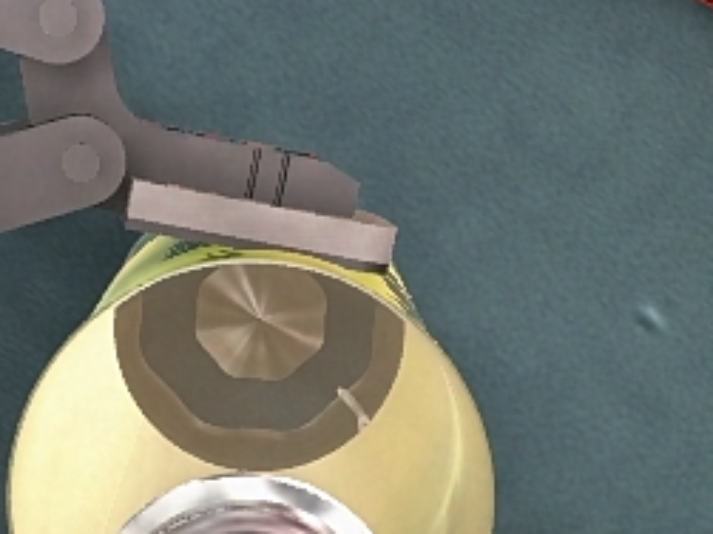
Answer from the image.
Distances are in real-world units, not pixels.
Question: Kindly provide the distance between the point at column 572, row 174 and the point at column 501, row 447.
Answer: 5.9 cm

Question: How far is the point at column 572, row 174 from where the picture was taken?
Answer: 38.5 cm

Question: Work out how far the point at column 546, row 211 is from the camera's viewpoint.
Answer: 38.6 cm

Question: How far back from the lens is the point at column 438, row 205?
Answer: 38.4 cm

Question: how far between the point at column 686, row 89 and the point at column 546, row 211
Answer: 3.7 cm

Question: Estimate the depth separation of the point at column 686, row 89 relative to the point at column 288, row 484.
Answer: 20.3 cm

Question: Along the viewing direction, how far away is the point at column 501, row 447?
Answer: 39.2 cm

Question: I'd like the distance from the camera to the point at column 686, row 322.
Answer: 39.1 cm

